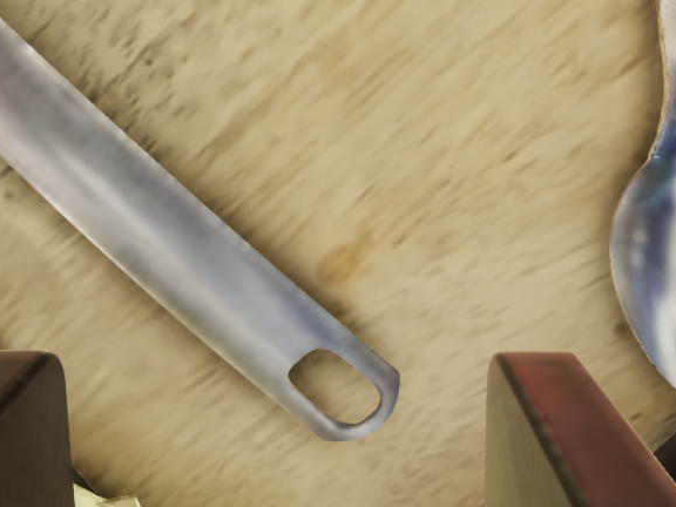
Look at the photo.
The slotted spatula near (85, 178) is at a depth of 0.15 meters.
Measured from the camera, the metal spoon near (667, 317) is 0.18 meters away.
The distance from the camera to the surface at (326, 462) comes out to 0.19 meters.
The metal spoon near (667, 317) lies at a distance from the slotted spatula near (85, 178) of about 0.13 meters.
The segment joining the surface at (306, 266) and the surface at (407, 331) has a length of 0.03 meters.
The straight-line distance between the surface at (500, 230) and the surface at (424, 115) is 0.03 meters.
